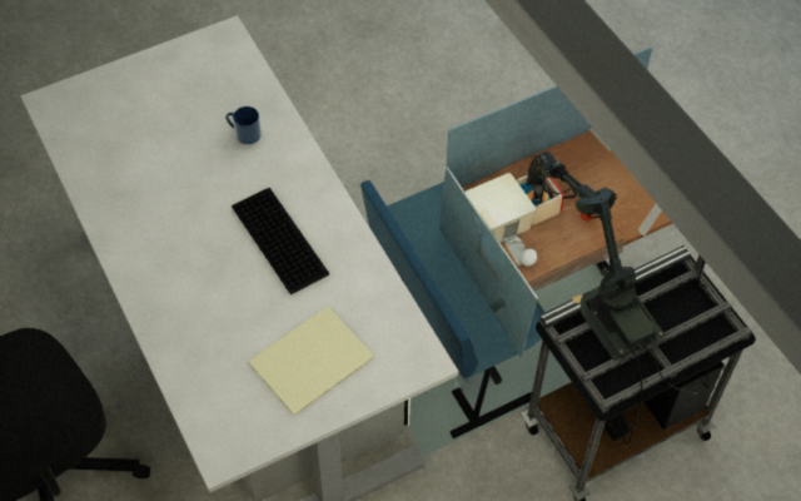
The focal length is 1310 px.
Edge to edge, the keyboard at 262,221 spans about 0.13m.
